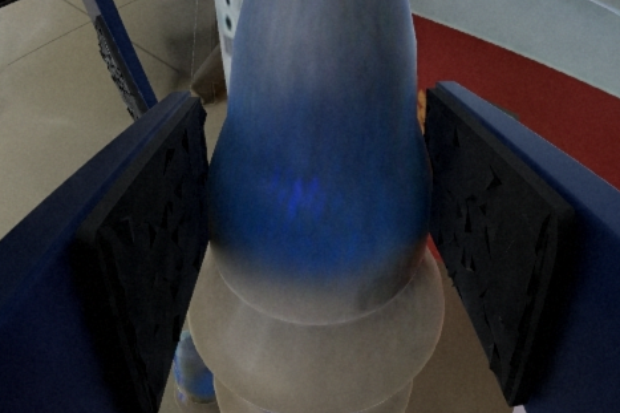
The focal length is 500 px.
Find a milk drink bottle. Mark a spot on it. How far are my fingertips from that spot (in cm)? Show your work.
Where the fingertips would meet: pixel (316, 157), depth ≈ 9.1 cm
Milk drink bottle: pixel (340, 227), depth ≈ 6.9 cm
Ahead = object depth - fingertip depth = 6.9 - 9.1 = -2.2 cm
Right of the fingertips ≈ 0.3 cm
Down from the fingertips ≈ 1.0 cm
Total distance = √(ahead² + right² + down²) = √((-2.2)² + 0.3² + 1.0²) = 2.4 cm
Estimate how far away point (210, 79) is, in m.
0.73
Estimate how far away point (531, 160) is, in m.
0.05
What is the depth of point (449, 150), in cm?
7.4
